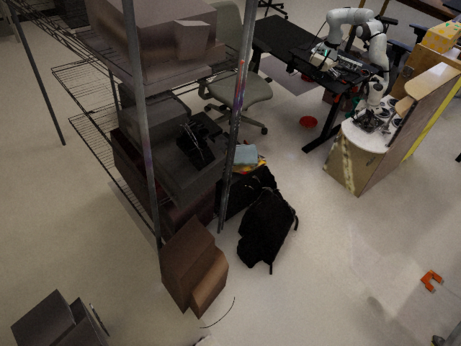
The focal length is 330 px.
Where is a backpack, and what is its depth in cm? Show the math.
Position in the image: (271, 220)
Endpoints: (246, 265), (283, 198)
Apparent span = sqrt((283 - 246)^2 + (265 - 198)^2) = 77 px
Physical span ≈ 51.7 cm
Distance = focal length * physical span / apparent span = 330 * 51.7 / 77 = 221.6 cm
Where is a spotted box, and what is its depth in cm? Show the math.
Position in the image: (451, 32)
Endpoints: (430, 28), (456, 41)
Apparent span = sqrt((456 - 430)^2 + (41 - 28)^2) = 29 px
Physical span ≈ 22.3 cm
Distance = focal length * physical span / apparent span = 330 * 22.3 / 29 = 253.8 cm
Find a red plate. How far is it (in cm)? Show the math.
Position in the image: (308, 122)
Endpoints: (299, 121), (317, 121)
Apparent span = 317 - 299 = 18 px
Physical span ≈ 17.9 cm
Distance = focal length * physical span / apparent span = 330 * 17.9 / 18 = 328.2 cm
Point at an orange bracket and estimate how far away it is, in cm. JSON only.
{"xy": [428, 275], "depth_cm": 232.6}
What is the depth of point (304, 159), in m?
2.998
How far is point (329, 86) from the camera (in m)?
2.543
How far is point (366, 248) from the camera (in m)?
2.441
